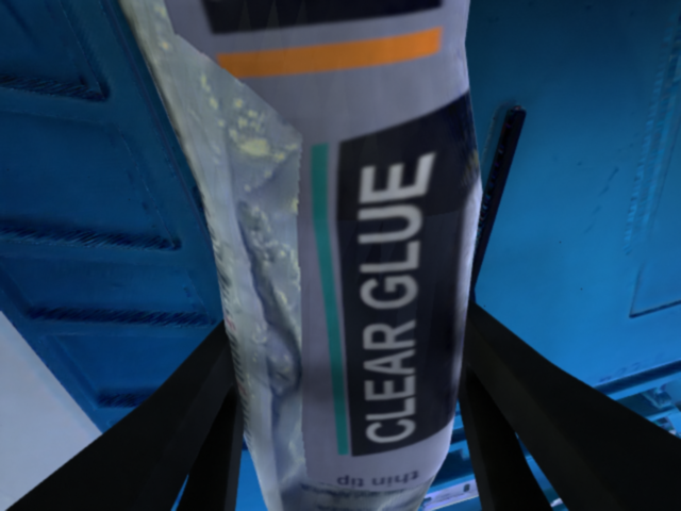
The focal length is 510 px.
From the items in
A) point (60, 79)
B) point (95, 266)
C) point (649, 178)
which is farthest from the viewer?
point (649, 178)

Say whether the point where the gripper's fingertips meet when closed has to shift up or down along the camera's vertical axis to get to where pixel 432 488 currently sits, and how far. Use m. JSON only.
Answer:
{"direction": "down", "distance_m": 0.073}

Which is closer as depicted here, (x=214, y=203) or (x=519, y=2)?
(x=214, y=203)

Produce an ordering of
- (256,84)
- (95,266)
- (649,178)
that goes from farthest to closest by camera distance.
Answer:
(649,178) > (95,266) > (256,84)

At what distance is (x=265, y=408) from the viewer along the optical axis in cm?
10.4

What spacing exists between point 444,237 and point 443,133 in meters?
0.016

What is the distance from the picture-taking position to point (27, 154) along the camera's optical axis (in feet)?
0.332

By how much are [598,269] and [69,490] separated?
0.152 m

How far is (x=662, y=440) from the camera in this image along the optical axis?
0.199ft

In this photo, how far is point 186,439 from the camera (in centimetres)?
7.6

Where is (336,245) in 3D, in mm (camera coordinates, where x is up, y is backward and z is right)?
(2, -78, -1)

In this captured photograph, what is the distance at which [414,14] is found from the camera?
0.070 m

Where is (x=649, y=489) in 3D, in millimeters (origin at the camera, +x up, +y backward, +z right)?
(-24, -53, 32)

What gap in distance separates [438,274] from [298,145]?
3.2 cm

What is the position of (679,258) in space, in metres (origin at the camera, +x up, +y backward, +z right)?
(-0.001, -0.168, 0.110)

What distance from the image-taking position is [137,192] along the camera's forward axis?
11.1 centimetres

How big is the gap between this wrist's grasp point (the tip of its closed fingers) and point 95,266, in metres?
0.060

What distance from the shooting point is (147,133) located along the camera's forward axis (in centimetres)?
9.9

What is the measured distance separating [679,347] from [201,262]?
0.604 feet

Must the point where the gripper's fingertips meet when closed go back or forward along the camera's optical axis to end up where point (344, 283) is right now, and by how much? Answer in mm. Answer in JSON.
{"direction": "back", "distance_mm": 34}

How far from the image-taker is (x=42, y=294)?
0.121 m

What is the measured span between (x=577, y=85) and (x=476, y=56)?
0.028 m

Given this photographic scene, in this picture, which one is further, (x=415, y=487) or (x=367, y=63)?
(x=415, y=487)

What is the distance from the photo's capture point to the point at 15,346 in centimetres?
13.0

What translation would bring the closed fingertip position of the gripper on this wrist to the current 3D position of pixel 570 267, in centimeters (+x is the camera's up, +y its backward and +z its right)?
(1.3, -4.0, 6.9)
